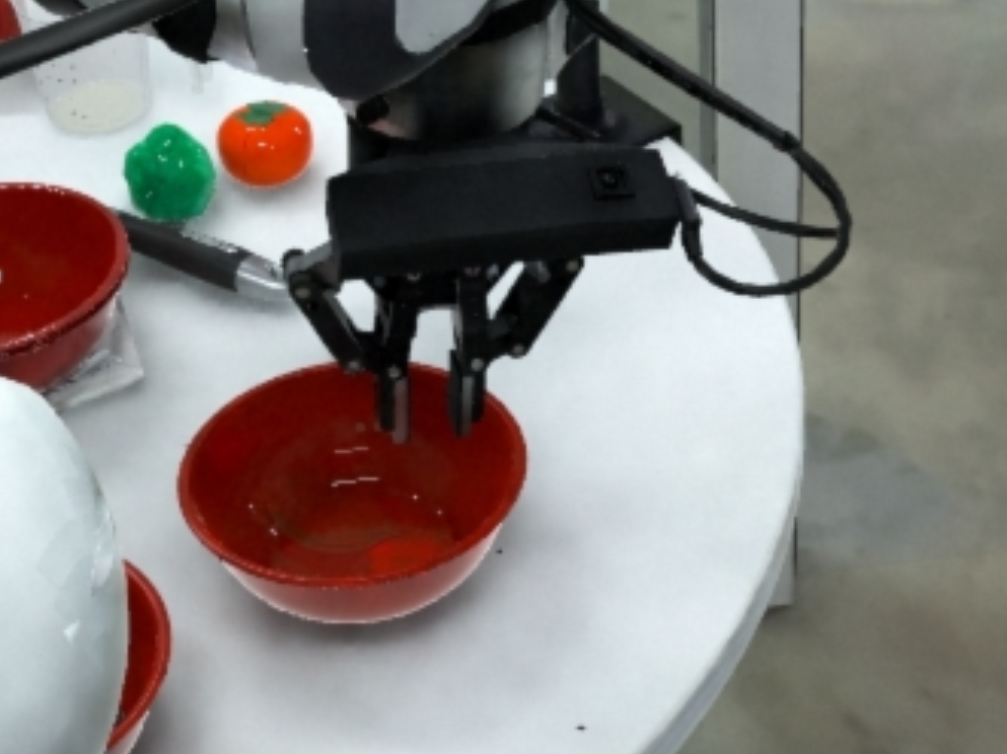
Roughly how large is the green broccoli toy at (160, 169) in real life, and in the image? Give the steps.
Physical size ~ 5.7 cm
Endpoints: (134, 143), (203, 212)
Apparent size = sqrt((203 - 134)**2 + (212 - 143)**2) = 98 px
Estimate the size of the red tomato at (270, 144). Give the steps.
Physical size ~ 5.7 cm
Endpoints: (216, 144), (313, 144)
Apparent size = 313 - 216 = 97 px
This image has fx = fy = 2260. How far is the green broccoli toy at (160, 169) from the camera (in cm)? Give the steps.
Distance from the camera = focal length * physical size / apparent size = 2260 * 5.7 / 98 = 131.4 cm
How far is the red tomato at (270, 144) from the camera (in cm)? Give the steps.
Distance from the camera = focal length * physical size / apparent size = 2260 * 5.7 / 97 = 132.8 cm
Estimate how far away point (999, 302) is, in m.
2.406
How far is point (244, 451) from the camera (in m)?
1.096
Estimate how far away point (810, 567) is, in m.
2.097
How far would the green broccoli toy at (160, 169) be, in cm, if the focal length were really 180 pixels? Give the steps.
Distance from the camera = focal length * physical size / apparent size = 180 * 5.7 / 98 = 10.5 cm
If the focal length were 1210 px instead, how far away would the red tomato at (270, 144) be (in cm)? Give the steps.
Distance from the camera = focal length * physical size / apparent size = 1210 * 5.7 / 97 = 71.1 cm
